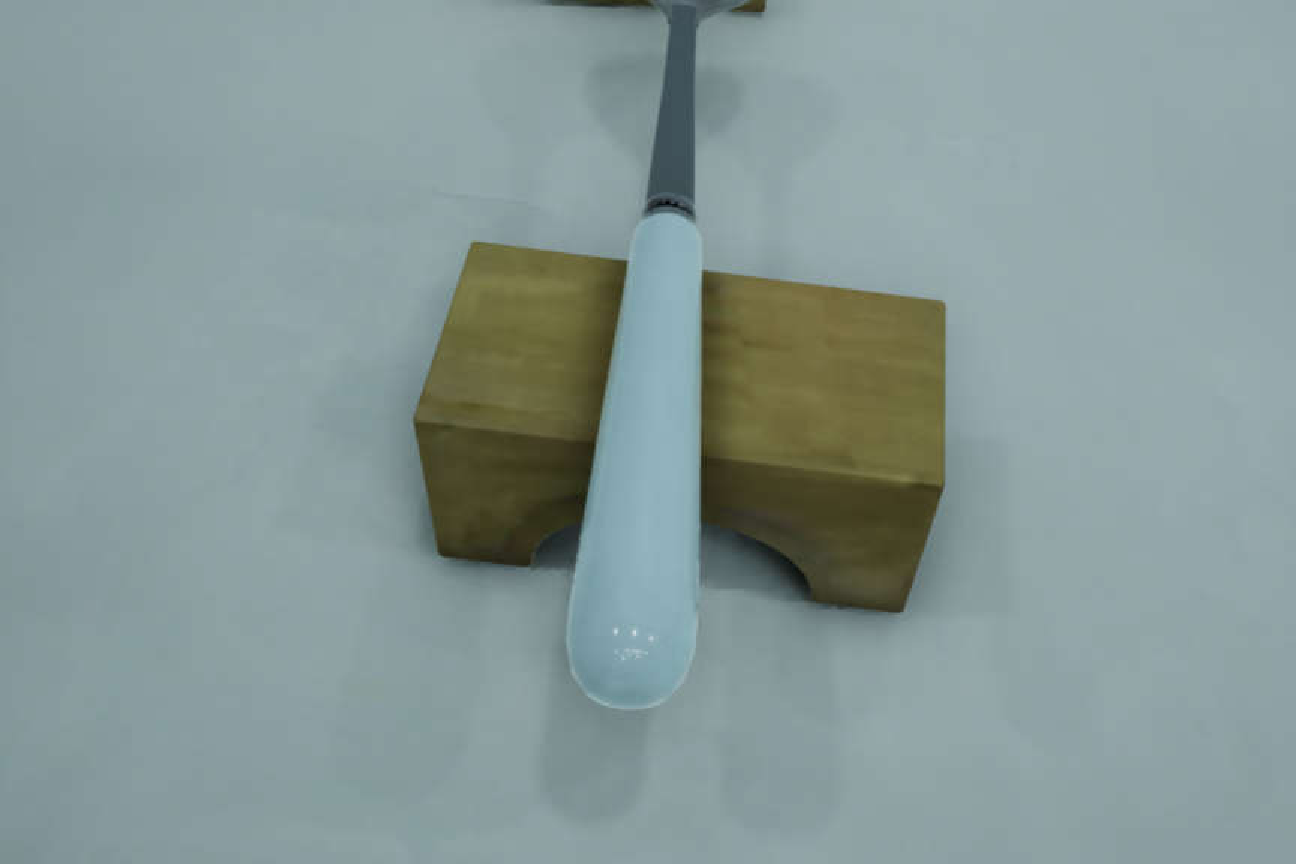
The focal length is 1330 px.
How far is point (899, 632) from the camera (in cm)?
16.8
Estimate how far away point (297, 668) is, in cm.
15.8
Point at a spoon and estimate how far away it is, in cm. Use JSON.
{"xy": [660, 432], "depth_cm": 13.4}
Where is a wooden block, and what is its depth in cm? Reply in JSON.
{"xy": [863, 470], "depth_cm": 14.7}
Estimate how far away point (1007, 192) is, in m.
0.223
